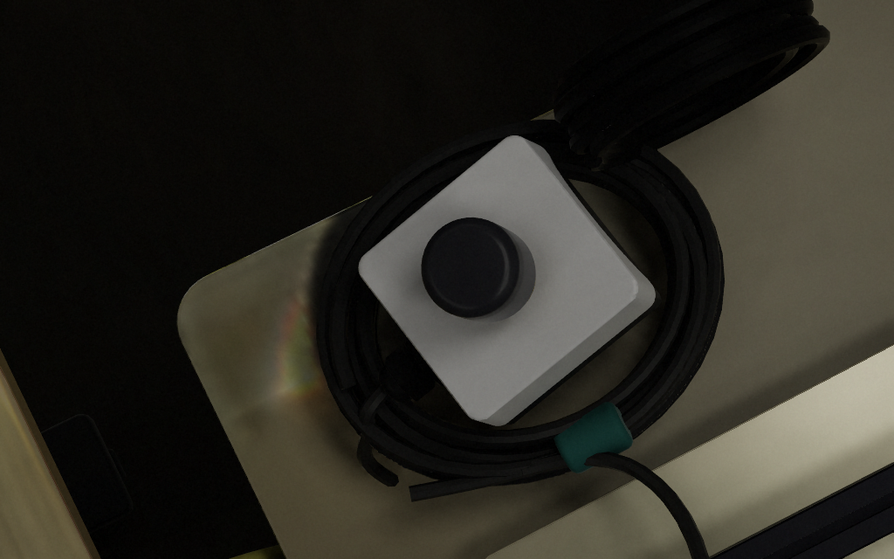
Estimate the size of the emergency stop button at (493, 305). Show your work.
Physical size: about 8.2 cm
Endpoints: (417, 211), (559, 386)
Apparent size = sqrt((559 - 417)^2 + (386 - 211)^2) = 225 px
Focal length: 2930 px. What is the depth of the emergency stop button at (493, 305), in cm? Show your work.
Distance = focal length * physical size / apparent size = 2930 * 8.2 / 225 = 106.8 cm
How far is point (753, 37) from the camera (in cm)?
101.0
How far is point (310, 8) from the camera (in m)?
1.953
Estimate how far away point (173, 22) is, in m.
1.954
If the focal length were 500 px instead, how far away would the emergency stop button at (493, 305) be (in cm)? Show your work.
Distance = focal length * physical size / apparent size = 500 * 8.2 / 225 = 18.2 cm
